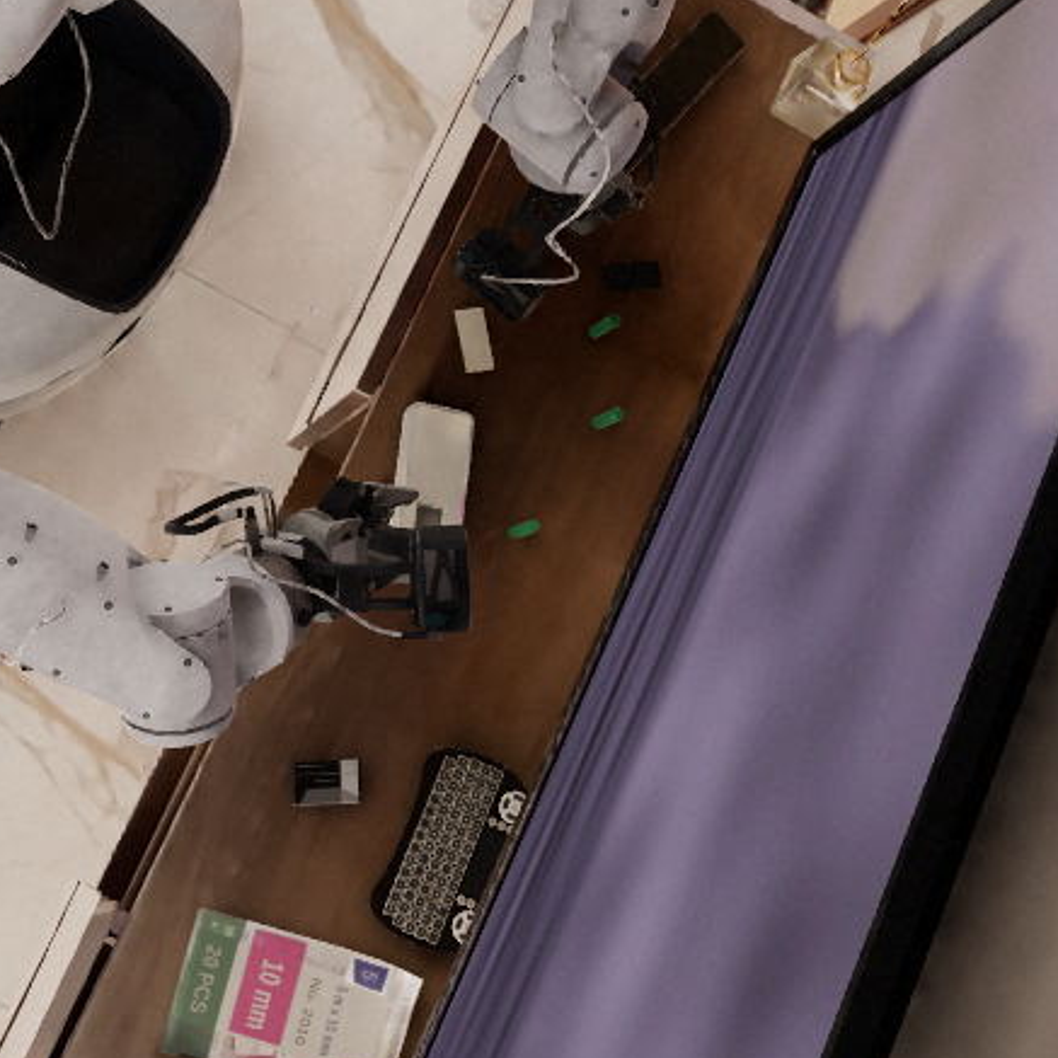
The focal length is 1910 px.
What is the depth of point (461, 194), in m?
1.53
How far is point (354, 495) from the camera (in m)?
1.30
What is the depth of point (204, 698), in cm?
115.5
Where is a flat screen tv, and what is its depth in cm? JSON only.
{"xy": [863, 618], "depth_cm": 90.4}
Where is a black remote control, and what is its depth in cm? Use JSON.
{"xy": [688, 66], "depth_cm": 157.5}
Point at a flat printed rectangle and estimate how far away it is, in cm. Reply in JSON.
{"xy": [226, 1015], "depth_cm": 137.9}
